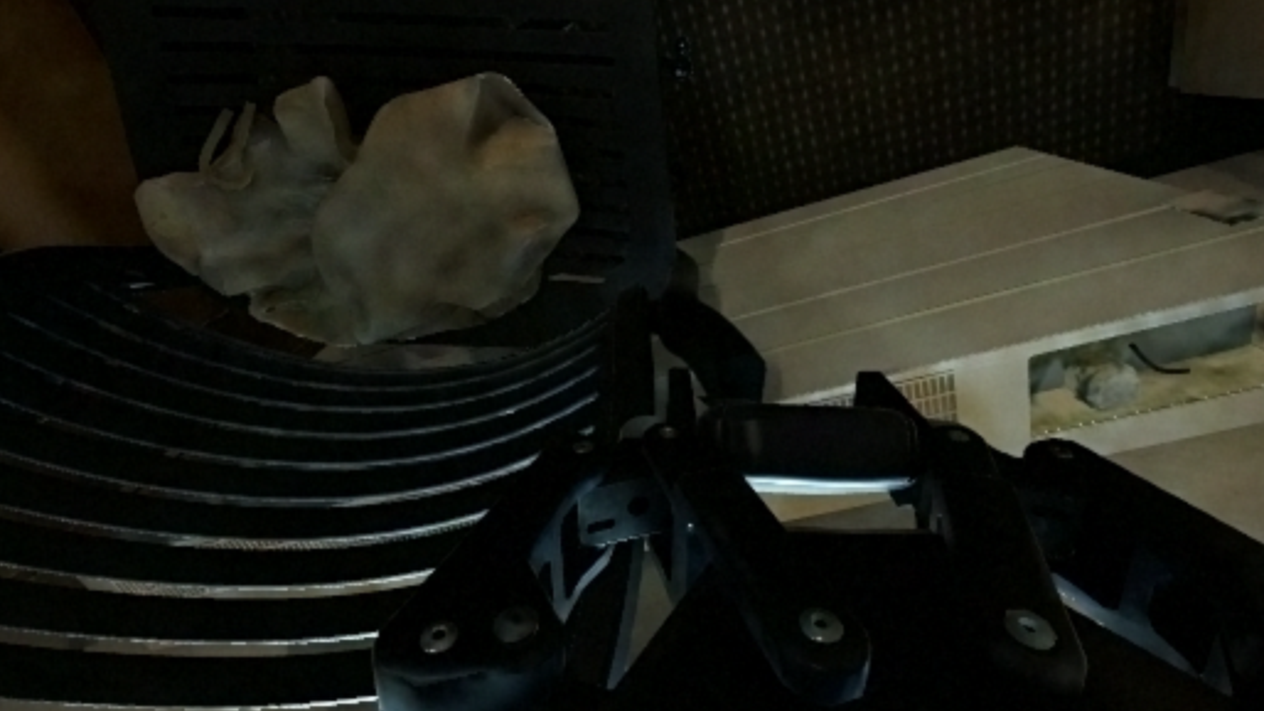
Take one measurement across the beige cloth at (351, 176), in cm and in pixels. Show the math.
True size: about 22.1 cm
Edge pixels: (333, 83), (384, 339)
Apparent size = sqrt((384 - 333)^2 + (339 - 83)^2) = 261 px
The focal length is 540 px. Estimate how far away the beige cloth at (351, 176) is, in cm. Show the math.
Depth = focal length * true size / apparent size = 540 * 22.1 / 261 = 45.7 cm
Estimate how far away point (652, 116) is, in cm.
44.6
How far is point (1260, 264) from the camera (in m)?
0.386
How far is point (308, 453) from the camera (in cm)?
34.7
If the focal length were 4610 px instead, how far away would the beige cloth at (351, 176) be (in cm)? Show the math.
Depth = focal length * true size / apparent size = 4610 * 22.1 / 261 = 390.3 cm
